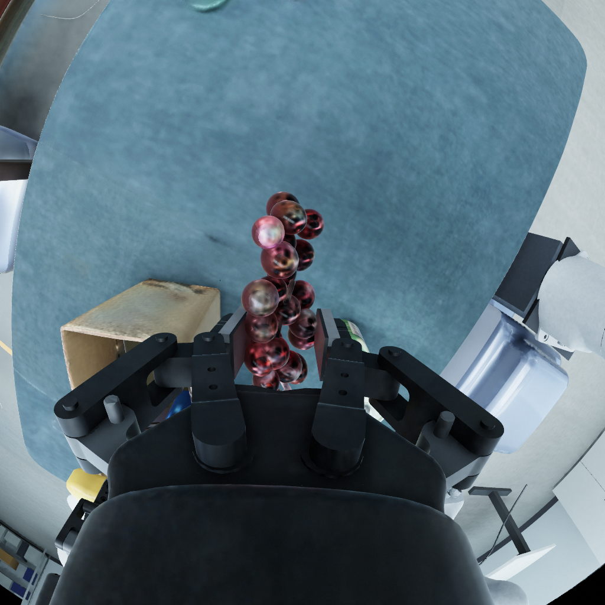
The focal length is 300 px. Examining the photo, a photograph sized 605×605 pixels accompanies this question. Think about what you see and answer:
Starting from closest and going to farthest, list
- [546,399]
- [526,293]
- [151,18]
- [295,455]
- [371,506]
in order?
[371,506] < [295,455] < [151,18] < [526,293] < [546,399]

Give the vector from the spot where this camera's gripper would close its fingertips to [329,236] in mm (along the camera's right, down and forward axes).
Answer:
(43, -92, 196)

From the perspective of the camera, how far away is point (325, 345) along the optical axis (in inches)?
4.95

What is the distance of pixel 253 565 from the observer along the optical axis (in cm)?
2.0

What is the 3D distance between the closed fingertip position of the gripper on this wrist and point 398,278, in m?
0.26

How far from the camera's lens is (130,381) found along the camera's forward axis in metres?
0.08

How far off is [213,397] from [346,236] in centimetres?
30.8

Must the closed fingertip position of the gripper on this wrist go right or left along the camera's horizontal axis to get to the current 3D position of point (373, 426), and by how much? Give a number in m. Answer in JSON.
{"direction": "right", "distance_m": 0.029}

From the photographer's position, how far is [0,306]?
1.11 meters

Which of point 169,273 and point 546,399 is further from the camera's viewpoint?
point 546,399

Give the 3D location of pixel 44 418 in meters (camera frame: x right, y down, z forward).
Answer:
(-0.550, 0.248, 0.445)

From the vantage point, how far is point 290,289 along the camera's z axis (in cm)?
14.4

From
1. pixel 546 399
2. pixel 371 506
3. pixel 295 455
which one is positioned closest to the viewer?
pixel 371 506

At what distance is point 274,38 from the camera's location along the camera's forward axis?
0.26m

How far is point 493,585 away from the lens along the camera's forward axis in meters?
0.24

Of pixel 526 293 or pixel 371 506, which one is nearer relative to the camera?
pixel 371 506

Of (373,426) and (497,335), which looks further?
(497,335)

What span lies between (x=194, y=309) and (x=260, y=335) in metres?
0.18

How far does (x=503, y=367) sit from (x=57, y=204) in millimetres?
766

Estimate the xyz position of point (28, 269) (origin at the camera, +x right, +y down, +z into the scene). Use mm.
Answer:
(-438, -52, 340)

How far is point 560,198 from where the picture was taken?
105.1 centimetres

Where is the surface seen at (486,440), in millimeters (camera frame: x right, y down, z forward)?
(52, 39, 68)

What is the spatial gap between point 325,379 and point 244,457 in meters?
0.03

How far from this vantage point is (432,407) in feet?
0.28

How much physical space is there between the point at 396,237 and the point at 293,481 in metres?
0.34

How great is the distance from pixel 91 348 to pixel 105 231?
0.545 ft

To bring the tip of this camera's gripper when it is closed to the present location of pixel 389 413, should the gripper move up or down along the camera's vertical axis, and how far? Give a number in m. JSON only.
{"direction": "down", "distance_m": 0.029}
